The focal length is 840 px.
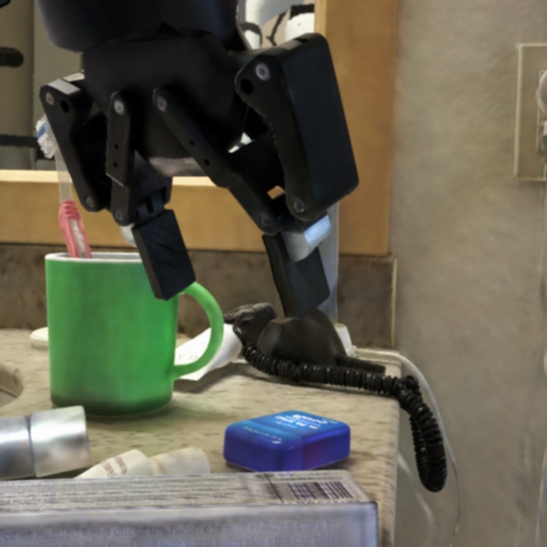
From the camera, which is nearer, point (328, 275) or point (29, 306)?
point (328, 275)

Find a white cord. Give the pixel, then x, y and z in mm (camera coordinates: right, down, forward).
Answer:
(383,354), at (85, 63, 651)

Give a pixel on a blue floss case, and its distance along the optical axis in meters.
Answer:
[261, 436], 0.367 meters

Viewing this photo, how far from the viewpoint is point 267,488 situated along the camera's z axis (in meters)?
0.256

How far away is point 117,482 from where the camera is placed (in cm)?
25.9

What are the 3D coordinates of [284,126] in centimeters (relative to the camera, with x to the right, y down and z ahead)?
(0.4, -4.9, 27.8)

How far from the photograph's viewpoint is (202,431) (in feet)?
1.431

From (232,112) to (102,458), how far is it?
174 millimetres

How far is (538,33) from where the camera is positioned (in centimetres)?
69.8

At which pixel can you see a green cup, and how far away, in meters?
[130, 333], 0.451 meters

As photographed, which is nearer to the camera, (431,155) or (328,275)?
(328,275)

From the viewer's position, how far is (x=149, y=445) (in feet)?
1.335

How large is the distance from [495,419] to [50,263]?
17.05 inches

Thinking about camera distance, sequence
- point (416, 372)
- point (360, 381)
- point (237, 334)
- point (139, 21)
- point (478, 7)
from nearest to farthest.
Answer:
point (139, 21) → point (360, 381) → point (237, 334) → point (416, 372) → point (478, 7)

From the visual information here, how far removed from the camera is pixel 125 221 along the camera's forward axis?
0.363m

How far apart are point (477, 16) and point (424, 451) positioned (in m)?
0.372

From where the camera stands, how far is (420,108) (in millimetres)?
717

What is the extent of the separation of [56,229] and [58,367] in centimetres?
31.9

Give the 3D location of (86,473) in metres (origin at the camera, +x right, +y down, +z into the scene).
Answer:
(-0.068, 0.073, 0.304)

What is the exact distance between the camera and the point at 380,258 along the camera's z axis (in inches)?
28.05
